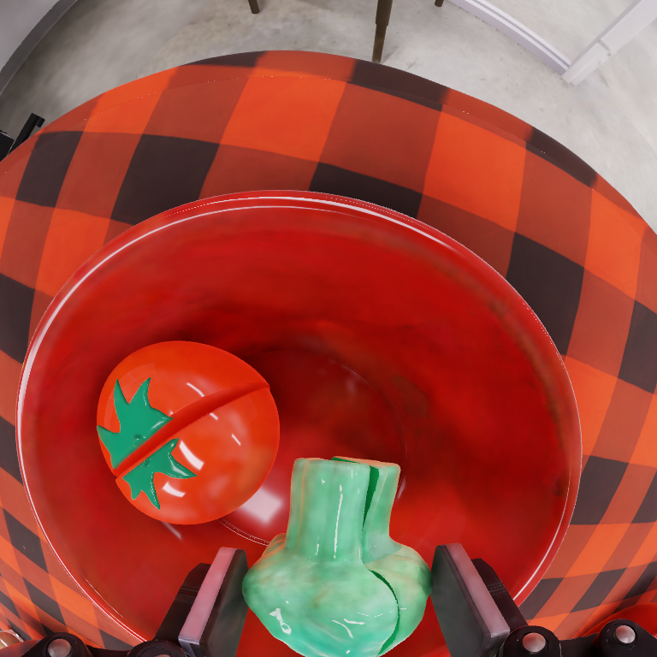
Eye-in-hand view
Is it the surface at (49, 148) or the red tomato seen at (160, 426) that's closer to the camera? The red tomato seen at (160, 426).
Which one is deeper in the image, the surface at (468, 444) or the surface at (223, 433)? The surface at (468, 444).
distance camera the green broccoli seen at (331, 557)
No need to be exact. 0.07 metres.
How far away from the viewer does the surface at (210, 336) sit? No need to be exact. 0.11 metres.
Distance of the surface at (112, 558) from the lens? No need to be exact. 0.08 metres.
How far away from the viewer does the surface at (629, 462) sit? No need to be exact. 0.12 metres.
